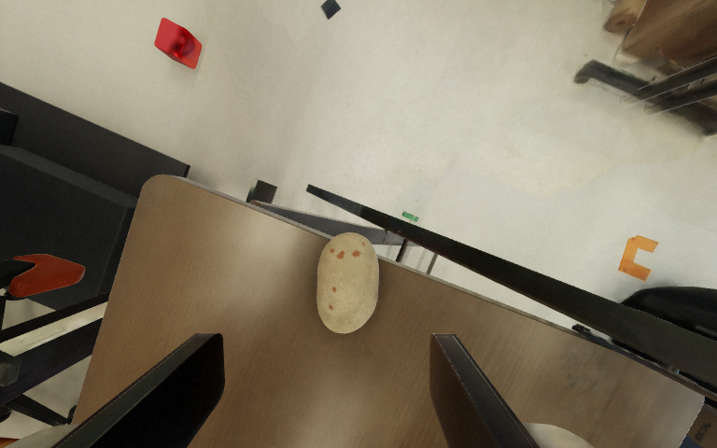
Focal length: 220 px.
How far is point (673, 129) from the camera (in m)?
0.82
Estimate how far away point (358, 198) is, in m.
0.86
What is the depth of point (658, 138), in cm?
82.6
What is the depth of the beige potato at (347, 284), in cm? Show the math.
Real size: about 6.0 cm
Opposite edges: (347, 232), (347, 333)
Apparent size = 333 - 232 = 101 px
Depth = focal length * real size / apparent size = 220 * 6.0 / 101 = 13.1 cm
